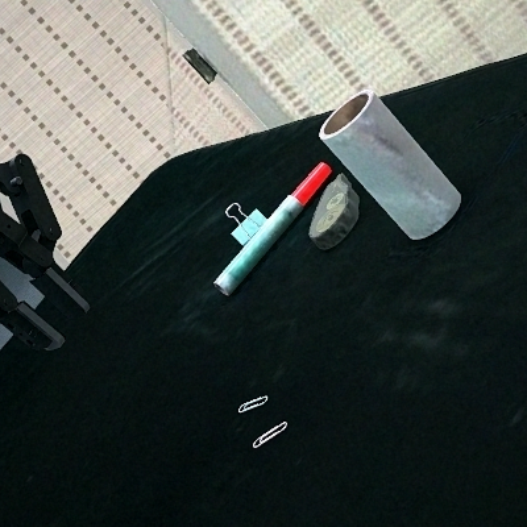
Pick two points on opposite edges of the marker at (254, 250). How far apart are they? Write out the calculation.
Physical span ≈ 10.3 cm
Edges: (220, 290), (297, 200)
Span in the image = sqrt((297 - 220)^2 + (290 - 200)^2) = 118 px
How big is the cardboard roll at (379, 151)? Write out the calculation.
Physical span ≈ 10.6 cm
Edges: (339, 106), (445, 224)
Span in the image = sqrt((445 - 339)^2 + (224 - 106)^2) = 159 px
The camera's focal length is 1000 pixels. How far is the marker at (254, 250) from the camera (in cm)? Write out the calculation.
Depth = focal length * physical span / span in the image = 1000 * 10.3 / 118 = 87.3 cm
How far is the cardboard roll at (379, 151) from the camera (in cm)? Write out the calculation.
Depth = focal length * physical span / span in the image = 1000 * 10.6 / 159 = 66.7 cm
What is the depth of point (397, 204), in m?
0.666
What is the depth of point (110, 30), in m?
1.611
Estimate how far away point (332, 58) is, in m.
1.170
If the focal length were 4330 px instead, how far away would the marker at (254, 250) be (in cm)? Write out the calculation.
Depth = focal length * physical span / span in the image = 4330 * 10.3 / 118 = 378.0 cm
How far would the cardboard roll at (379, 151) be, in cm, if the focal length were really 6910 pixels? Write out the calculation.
Depth = focal length * physical span / span in the image = 6910 * 10.6 / 159 = 460.7 cm
